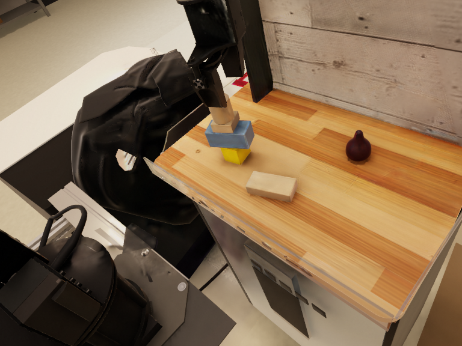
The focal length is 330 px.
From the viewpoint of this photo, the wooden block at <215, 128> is 17 in away.
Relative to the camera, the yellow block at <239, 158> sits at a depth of 18 in.
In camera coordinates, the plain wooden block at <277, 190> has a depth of 16 in.
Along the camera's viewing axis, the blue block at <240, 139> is 17 in out.
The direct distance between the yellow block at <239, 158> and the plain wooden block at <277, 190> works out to 3 in.
